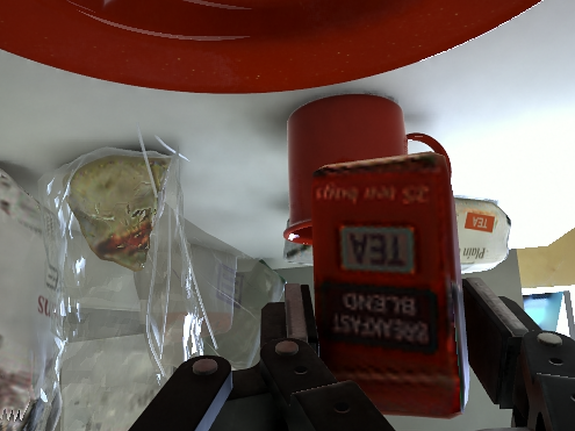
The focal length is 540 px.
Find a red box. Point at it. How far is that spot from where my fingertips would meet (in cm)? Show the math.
Where the fingertips would meet: at (381, 308), depth ≈ 17.3 cm
Red box: at (360, 271), depth ≈ 14.1 cm
Forward = object depth - fingertip depth = 14.1 - 17.3 = -3.2 cm
Right of the fingertips ≈ -1.1 cm
Down from the fingertips ≈ -1.4 cm
Total distance = √(forward² + right² + down²) = √((-3.2)² + (-1.1)² + (-1.4)²) = 3.7 cm
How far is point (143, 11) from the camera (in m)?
0.22
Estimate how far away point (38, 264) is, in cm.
42.1
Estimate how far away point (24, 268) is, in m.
0.41
